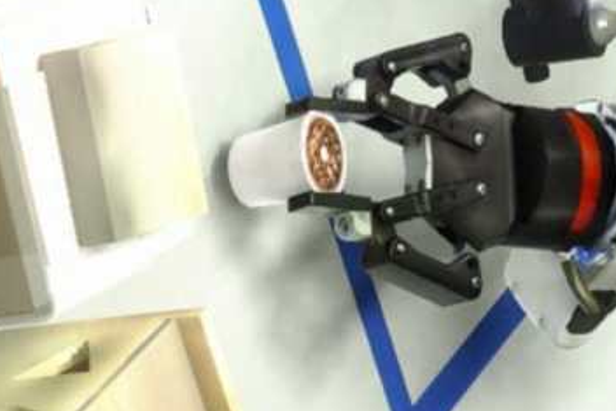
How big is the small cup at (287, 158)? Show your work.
Real size ≈ 5.9 cm
Endpoints: (227, 170), (344, 147)
Apparent size = √((344 - 227)² + (170 - 147)²) = 119 px
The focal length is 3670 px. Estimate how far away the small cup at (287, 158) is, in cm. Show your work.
Distance = focal length × real size / apparent size = 3670 × 5.9 / 119 = 182.0 cm
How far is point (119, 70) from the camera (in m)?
1.463
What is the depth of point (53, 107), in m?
1.440
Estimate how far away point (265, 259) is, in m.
1.856
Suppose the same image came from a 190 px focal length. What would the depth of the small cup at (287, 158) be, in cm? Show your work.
Distance = focal length × real size / apparent size = 190 × 5.9 / 119 = 9.4 cm
